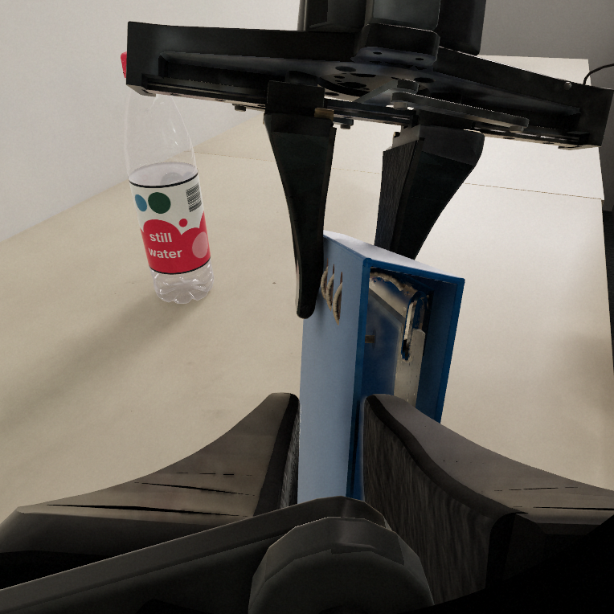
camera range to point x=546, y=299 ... 19.6 inches.
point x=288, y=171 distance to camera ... 6.3 inches.
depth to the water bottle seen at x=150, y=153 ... 16.4 inches.
